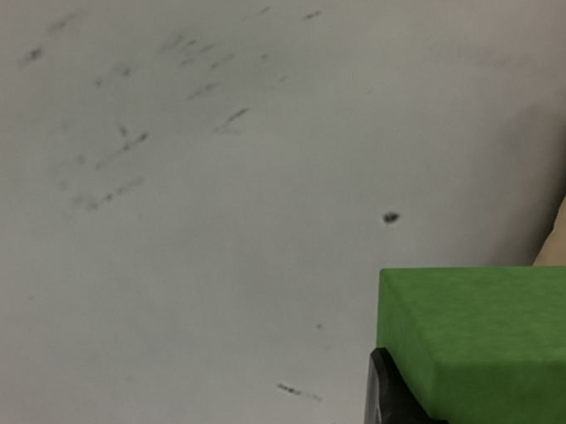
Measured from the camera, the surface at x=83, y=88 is 18.4 centimeters away.
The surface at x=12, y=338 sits 20.1 centimeters from the camera.
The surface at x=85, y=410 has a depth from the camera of 21.0 centimeters.
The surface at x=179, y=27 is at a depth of 18.2 centimeters.
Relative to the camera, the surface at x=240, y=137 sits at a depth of 19.2 centimeters.
